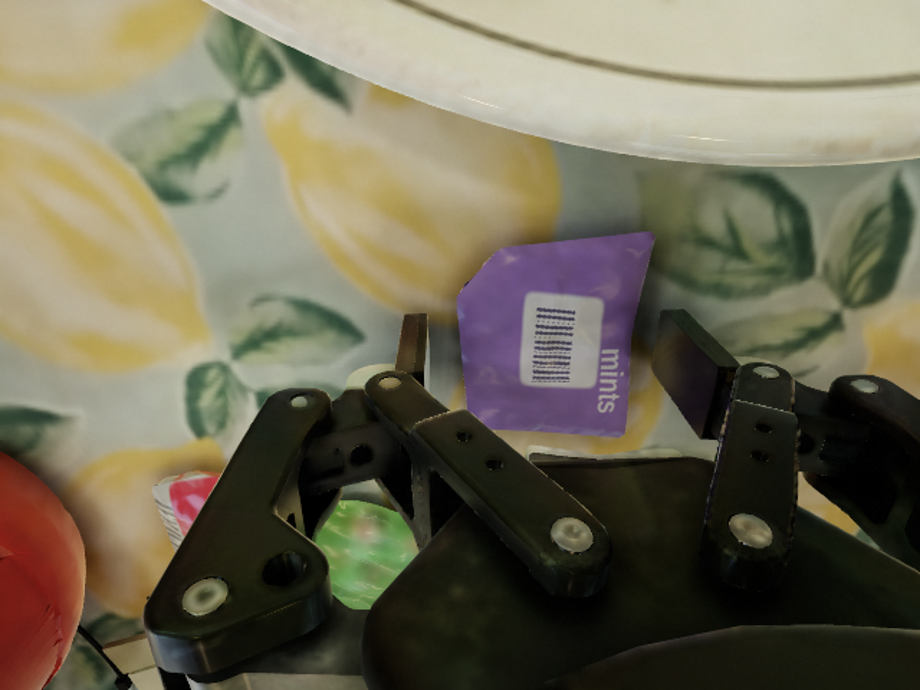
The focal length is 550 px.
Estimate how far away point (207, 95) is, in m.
0.134
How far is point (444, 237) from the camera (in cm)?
15.3
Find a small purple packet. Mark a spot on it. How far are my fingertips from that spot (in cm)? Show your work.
Where the fingertips would meet: pixel (537, 330), depth ≈ 17.5 cm
Small purple packet: pixel (513, 351), depth ≈ 16.2 cm
Forward = object depth − fingertip depth = 16.2 − 17.5 = -1.3 cm
Right of the fingertips ≈ -0.9 cm
Down from the fingertips ≈ 0.6 cm
Straight-line distance = √(forward² + right² + down²) = √((-1.3)² + (-0.9)² + 0.6²) = 1.7 cm
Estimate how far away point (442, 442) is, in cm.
9.6
